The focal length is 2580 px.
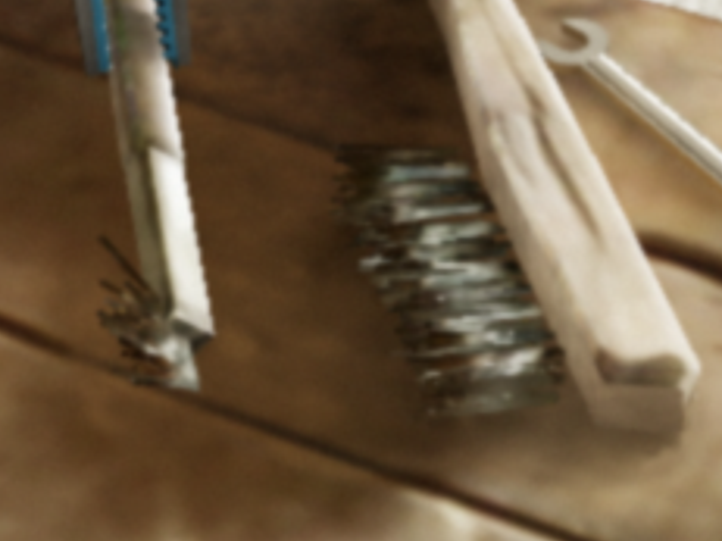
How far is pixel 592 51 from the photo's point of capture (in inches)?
30.69

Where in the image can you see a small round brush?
(185, 304)

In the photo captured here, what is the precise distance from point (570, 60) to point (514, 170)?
0.255 feet

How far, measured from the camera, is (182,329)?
0.625 meters

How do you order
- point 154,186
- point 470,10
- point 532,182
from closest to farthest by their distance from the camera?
point 154,186, point 532,182, point 470,10

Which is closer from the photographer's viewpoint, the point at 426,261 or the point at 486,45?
the point at 426,261

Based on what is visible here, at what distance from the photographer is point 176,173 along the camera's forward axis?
668 millimetres

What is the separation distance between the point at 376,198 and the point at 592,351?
82mm

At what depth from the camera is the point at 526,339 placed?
2.194 feet

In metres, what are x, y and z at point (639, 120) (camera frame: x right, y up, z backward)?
(0.081, 0.044, -0.760)

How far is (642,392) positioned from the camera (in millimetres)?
662

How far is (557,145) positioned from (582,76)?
0.065 metres

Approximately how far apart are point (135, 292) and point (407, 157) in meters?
0.123

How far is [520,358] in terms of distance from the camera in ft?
2.169

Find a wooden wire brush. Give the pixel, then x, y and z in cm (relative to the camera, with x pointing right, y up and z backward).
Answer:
(517,101), at (4.4, 4.8, -73.3)

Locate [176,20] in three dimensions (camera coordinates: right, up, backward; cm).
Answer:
(-5.0, 6.8, -69.6)

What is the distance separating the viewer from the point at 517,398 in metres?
0.673

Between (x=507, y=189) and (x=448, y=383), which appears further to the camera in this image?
(x=507, y=189)

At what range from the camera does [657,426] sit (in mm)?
670
